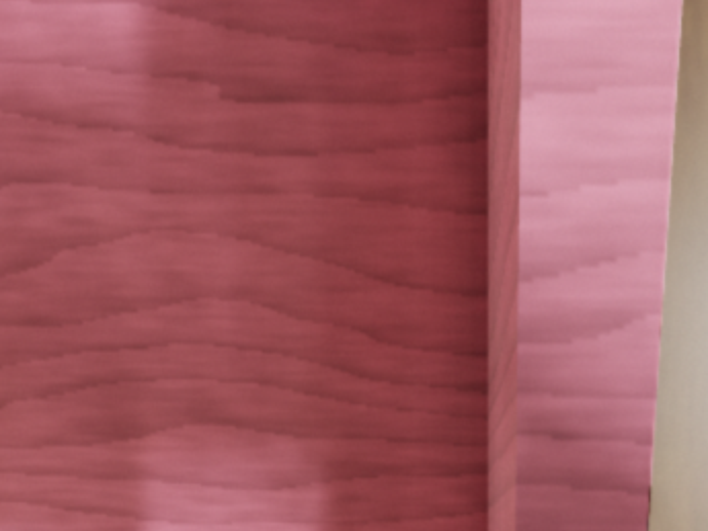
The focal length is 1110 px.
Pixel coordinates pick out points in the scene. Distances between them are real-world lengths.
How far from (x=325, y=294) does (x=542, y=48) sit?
4.8 cm

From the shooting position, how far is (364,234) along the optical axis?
9.8 cm

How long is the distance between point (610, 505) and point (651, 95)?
2.5 centimetres

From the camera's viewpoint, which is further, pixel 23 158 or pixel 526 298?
pixel 23 158

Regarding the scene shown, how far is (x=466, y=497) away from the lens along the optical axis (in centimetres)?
10.8

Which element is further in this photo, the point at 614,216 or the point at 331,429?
the point at 331,429

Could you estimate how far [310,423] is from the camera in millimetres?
106

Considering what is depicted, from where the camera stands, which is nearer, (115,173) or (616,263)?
(616,263)

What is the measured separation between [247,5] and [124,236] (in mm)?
24

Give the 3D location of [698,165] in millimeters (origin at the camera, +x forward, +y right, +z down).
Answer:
(99, 31, -9)

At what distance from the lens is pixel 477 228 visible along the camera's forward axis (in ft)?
0.319

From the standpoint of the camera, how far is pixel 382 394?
10.4 centimetres

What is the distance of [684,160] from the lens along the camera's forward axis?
0.098 m

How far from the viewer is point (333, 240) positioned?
0.323 feet

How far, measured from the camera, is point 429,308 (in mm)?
100

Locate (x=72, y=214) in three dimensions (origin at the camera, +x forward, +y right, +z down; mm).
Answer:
(99, -25, -5)

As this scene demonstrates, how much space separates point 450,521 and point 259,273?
0.032 metres

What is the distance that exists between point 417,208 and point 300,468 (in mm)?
29

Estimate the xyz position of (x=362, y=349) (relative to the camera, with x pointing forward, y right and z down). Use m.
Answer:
(0.102, 0.001, 0.008)

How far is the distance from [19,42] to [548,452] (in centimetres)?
5.7

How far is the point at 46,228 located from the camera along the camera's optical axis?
10.0cm
